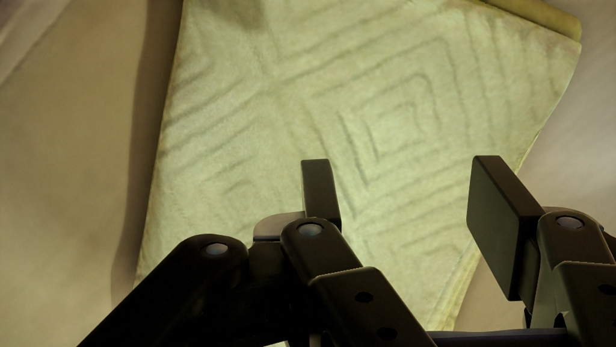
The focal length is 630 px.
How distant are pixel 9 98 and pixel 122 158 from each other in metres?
0.057

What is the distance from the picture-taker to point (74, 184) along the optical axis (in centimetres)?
30.8

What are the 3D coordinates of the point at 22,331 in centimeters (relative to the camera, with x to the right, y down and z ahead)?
(-15.4, 8.5, 34.0)

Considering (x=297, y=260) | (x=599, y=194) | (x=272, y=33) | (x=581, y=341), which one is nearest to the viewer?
(x=581, y=341)

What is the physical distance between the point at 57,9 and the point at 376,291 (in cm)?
23.2

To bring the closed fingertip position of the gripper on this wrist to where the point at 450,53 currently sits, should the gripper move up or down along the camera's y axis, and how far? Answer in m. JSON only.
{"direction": "up", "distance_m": 0.052}

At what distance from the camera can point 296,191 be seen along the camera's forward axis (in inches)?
10.71

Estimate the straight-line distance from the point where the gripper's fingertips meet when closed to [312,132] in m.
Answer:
0.093

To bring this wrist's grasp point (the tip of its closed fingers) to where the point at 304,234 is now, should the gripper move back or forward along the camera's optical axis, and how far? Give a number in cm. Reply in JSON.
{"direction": "back", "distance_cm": 5.0}

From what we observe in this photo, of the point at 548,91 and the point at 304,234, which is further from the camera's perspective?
the point at 548,91

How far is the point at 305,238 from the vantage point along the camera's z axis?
0.121 m

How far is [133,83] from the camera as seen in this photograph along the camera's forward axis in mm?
289

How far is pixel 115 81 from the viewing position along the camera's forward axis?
288mm

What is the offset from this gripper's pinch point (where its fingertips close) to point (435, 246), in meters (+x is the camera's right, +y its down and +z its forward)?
(0.035, 0.030, 0.122)

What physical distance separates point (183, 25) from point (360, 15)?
0.232 feet

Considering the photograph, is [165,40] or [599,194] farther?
[599,194]

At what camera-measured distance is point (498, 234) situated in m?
0.149

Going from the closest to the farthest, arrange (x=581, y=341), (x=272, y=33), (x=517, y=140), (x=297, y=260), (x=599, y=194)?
(x=581, y=341) → (x=297, y=260) → (x=272, y=33) → (x=517, y=140) → (x=599, y=194)

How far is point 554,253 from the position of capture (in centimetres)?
11.6

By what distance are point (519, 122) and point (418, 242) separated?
0.071 metres

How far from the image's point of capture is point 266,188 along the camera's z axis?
0.272 meters

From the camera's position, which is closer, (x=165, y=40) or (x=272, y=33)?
(x=272, y=33)

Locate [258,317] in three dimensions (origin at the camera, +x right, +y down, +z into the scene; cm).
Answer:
(-0.9, 2.8, 12.2)

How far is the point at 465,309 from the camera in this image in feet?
1.133

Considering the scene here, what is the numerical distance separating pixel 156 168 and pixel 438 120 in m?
0.126

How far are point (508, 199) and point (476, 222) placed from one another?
0.023 m

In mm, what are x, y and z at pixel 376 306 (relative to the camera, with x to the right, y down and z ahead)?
(10, 20, 95)
